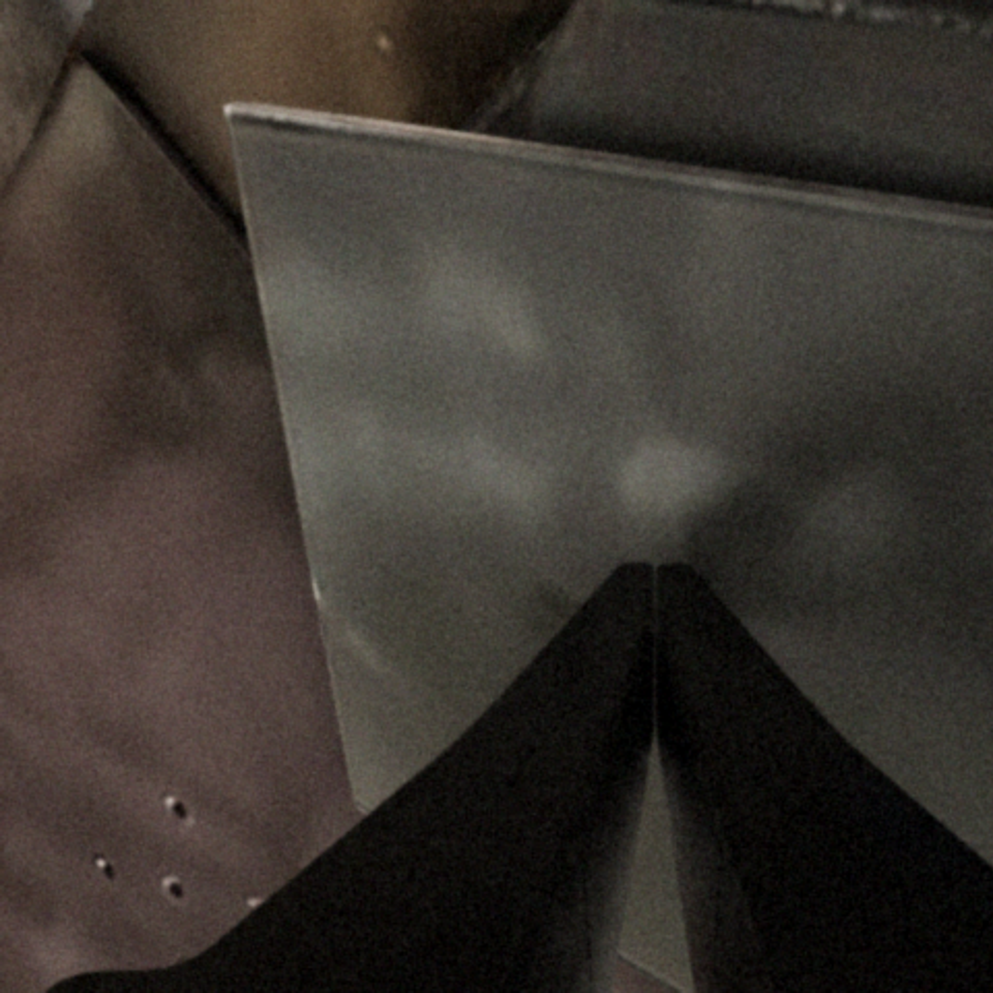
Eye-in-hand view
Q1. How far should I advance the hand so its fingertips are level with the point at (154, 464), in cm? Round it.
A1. 7

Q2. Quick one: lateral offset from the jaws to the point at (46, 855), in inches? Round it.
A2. left by 5

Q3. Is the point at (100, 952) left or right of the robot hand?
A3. left

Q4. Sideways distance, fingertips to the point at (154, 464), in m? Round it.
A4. left by 0.09

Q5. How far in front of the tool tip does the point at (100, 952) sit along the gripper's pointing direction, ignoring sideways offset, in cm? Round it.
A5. 4

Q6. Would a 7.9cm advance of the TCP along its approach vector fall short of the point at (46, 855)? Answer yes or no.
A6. No

